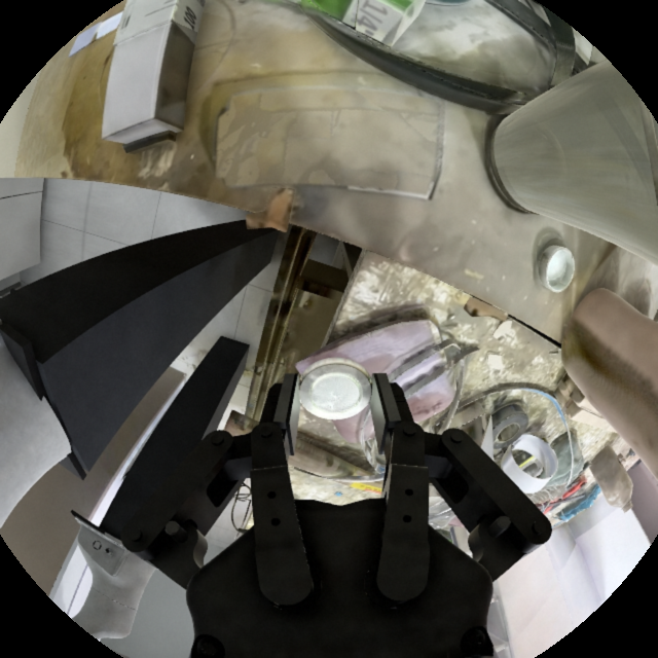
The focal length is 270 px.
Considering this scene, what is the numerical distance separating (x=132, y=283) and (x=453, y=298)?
13.18 inches

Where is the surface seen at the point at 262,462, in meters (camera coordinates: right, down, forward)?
(-0.022, 0.045, 0.081)

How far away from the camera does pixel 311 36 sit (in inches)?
3.04

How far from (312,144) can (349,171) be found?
0.89 inches

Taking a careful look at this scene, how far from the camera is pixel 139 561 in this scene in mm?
301

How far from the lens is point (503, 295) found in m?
0.138

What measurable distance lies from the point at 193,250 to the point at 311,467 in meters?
0.386

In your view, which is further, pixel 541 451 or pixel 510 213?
pixel 541 451

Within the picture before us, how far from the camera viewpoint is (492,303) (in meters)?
0.140

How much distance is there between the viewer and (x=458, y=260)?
13.0cm

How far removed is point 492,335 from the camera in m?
0.234

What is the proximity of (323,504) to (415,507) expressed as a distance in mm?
28

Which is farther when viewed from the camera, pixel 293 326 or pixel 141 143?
pixel 293 326

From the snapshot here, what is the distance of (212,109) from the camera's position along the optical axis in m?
0.096

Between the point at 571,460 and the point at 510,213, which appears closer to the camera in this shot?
the point at 510,213

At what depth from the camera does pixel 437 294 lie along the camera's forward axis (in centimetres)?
21.7

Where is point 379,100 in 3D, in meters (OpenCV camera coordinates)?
(0.025, -0.112, 0.095)
